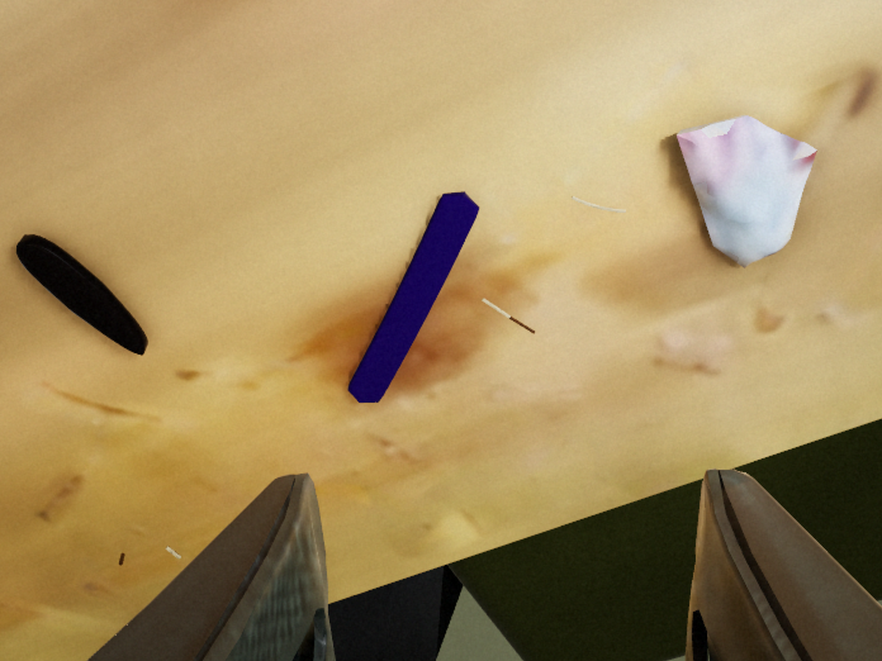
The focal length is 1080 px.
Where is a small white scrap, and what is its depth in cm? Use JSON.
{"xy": [760, 208], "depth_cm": 26.8}
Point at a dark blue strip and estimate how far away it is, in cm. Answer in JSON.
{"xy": [401, 337], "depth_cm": 30.7}
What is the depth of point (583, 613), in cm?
81.4
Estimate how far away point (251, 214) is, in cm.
29.1
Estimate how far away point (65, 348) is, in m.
0.321
